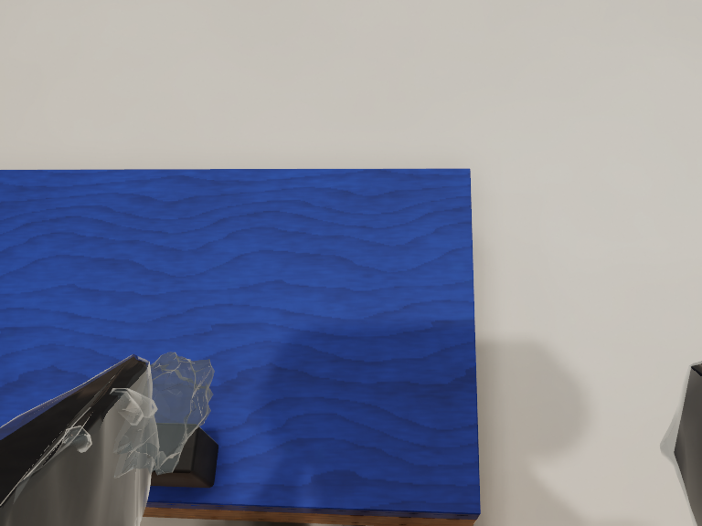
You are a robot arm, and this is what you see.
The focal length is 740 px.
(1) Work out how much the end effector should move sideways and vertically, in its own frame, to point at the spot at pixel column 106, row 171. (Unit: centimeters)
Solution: left by 8.6, then down by 2.5
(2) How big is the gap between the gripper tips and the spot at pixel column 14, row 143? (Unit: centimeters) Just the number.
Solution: 26.7
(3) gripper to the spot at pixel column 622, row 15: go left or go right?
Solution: right
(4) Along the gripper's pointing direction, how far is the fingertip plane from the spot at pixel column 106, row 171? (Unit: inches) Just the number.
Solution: 6.8
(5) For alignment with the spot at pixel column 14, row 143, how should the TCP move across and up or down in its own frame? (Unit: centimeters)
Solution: left by 13.9, then down by 2.9
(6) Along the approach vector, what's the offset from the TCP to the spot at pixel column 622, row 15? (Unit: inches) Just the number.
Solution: 9.9
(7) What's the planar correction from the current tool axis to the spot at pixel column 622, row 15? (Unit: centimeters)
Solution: right by 10.3, then up by 1.7
